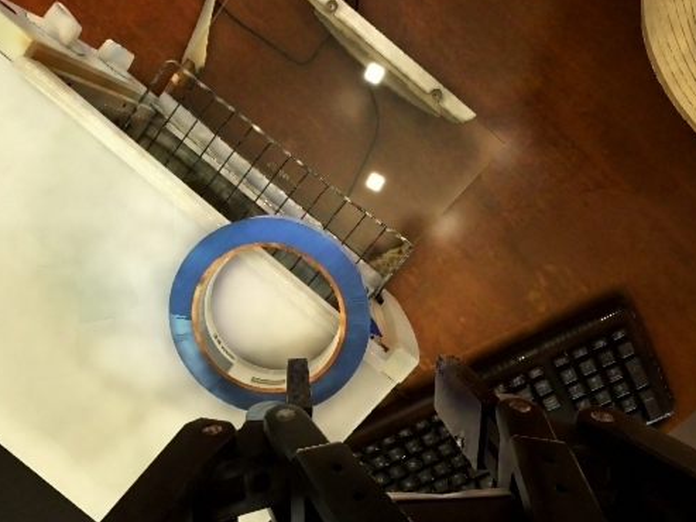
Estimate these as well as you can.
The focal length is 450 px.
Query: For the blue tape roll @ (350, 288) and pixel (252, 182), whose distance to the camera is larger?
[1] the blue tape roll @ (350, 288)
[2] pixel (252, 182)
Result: [2] pixel (252, 182)
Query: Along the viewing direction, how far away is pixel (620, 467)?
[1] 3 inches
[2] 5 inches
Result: [2] 5 inches
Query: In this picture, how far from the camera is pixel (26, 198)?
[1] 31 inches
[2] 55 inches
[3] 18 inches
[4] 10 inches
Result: [4] 10 inches
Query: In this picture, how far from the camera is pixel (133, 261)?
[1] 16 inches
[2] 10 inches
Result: [2] 10 inches
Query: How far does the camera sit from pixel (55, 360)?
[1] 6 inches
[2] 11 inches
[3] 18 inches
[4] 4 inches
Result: [2] 11 inches
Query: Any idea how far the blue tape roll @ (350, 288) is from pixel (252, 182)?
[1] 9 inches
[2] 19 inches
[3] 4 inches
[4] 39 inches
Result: [1] 9 inches
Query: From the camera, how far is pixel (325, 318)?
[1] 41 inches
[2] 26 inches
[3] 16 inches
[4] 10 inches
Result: [4] 10 inches
